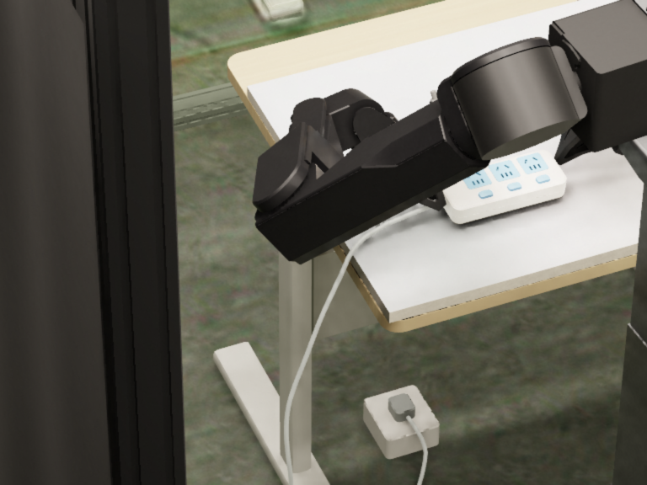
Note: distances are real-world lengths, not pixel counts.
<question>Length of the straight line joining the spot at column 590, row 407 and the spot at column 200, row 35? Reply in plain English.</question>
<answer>Straight-line distance, the spot at column 590, row 407 to the spot at column 200, row 35: 113 cm.</answer>
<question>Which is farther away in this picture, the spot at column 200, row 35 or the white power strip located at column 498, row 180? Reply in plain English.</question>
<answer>Given the spot at column 200, row 35 and the white power strip located at column 498, row 180, the farther one from the lens is the spot at column 200, row 35.</answer>
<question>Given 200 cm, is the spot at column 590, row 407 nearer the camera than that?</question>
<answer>no</answer>
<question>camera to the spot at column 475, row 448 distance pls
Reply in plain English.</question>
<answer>From the lens, the spot at column 475, row 448 is about 487 cm away.</answer>
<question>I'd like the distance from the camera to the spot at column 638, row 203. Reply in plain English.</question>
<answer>The depth at the spot at column 638, row 203 is 421 cm.</answer>
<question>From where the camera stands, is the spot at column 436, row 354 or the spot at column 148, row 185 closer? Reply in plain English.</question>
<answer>In the comparison between the spot at column 436, row 354 and the spot at column 148, row 185, the closer to the camera is the spot at column 148, row 185.</answer>
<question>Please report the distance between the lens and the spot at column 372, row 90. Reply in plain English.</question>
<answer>The range from the camera to the spot at column 372, row 90 is 439 cm.</answer>
